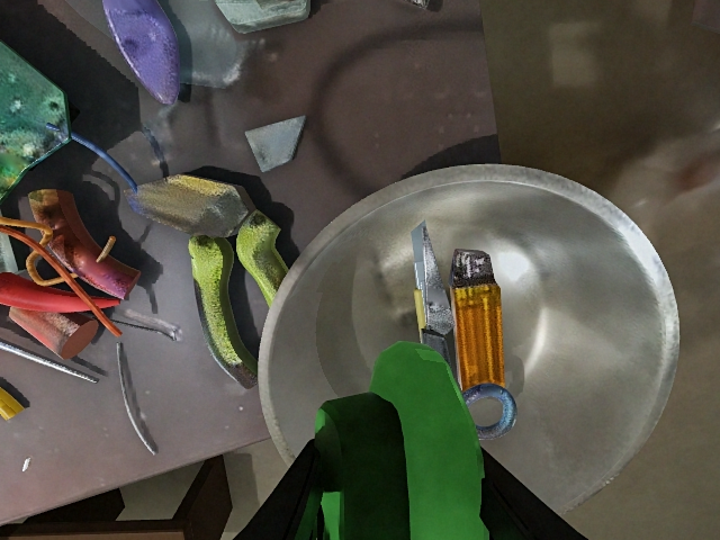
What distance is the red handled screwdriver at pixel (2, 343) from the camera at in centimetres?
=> Looks like 17.3 cm.
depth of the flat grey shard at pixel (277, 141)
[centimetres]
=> Approximately 15.6 cm.
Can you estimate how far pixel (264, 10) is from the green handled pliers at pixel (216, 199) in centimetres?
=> Around 8.5 cm.
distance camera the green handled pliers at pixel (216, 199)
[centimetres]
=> Close to 15.1 cm.
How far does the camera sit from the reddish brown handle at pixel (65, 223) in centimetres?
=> Close to 15.1 cm.
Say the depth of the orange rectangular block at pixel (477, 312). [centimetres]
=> Depth: 16.6 cm.
